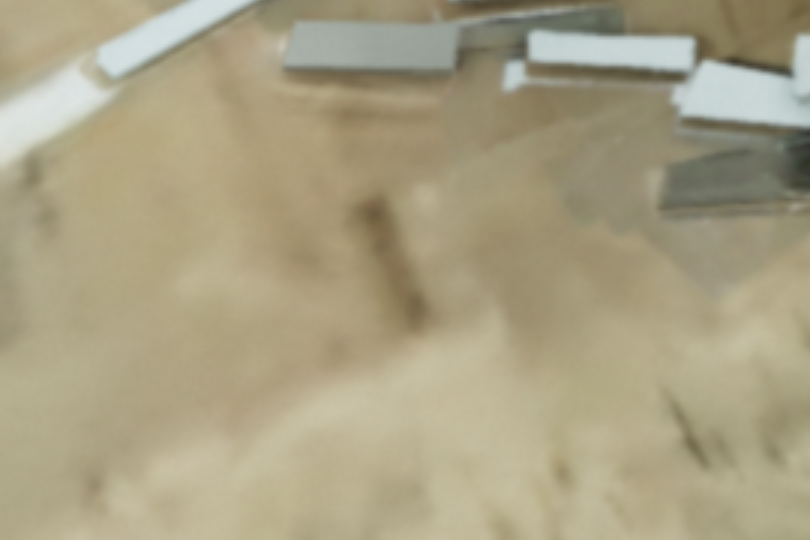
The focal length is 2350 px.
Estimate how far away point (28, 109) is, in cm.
187.0
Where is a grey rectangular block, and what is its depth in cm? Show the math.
Position in the image: (349, 37)
Opposite edges: (288, 45), (455, 51)
Size in pixels = sqrt((455 - 288)^2 + (51 - 45)^2) = 167 px
Physical size: about 13.2 cm
Distance = focal length * physical size / size in pixels = 2350 * 13.2 / 167 = 185.7 cm
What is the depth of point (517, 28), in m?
1.812
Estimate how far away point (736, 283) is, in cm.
165.4
